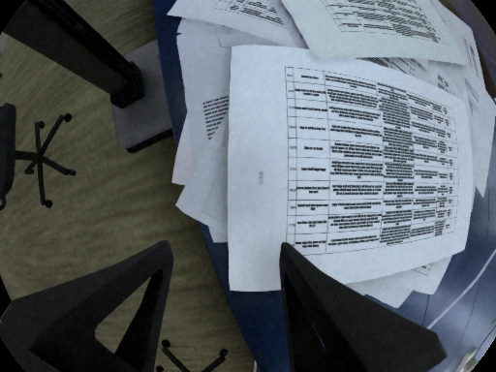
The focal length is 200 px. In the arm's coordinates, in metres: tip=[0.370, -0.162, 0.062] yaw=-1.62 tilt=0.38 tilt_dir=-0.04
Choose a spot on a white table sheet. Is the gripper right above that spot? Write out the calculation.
White table sheet: at (390, 153)
Going straight down, the gripper lands at: (233, 224)
Error right in the image ≈ 0.143 m
Error up in the image ≈ 0.060 m
Image right, in the arm's axes = (cos(yaw), sin(yaw)) = (cos(-1.62), sin(-1.62)) = (-0.049, -0.999)
Image up, in the arm's axes = (-sin(yaw), cos(yaw)) = (0.999, -0.049)
Move = error right · image right + error up · image up = 0.143 · (-0.049, -0.999) + 0.060 · (0.999, -0.049) = (0.053, -0.146) m
New position = tip + move = (0.370, -0.162) + (0.053, -0.146) = (0.423, -0.308) m
Length of the move = √(0.053² + (-0.146)²) = 0.155 m
Lined up (within 0.02 m)? 0.155 ≥ 0.02, so no
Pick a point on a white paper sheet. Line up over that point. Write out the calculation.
White paper sheet: at (445, 85)
Going straight down, the gripper lands at: (233, 224)
Error right in the image ≈ 0.280 m
Error up in the image ≈ 0.167 m
Image right, in the arm's axes = (cos(yaw), sin(yaw)) = (cos(-1.62), sin(-1.62)) = (-0.049, -0.999)
Image up, in the arm's axes = (-sin(yaw), cos(yaw)) = (0.999, -0.049)
Move = error right · image right + error up · image up = 0.280 · (-0.049, -0.999) + 0.167 · (0.999, -0.049) = (0.153, -0.288) m
New position = tip + move = (0.370, -0.162) + (0.153, -0.288) = (0.523, -0.450) m
Length of the move = √(0.153² + (-0.288)²) = 0.326 m
Lined up to begin with (within 0.02 m)? 0.326 ≥ 0.02, so no
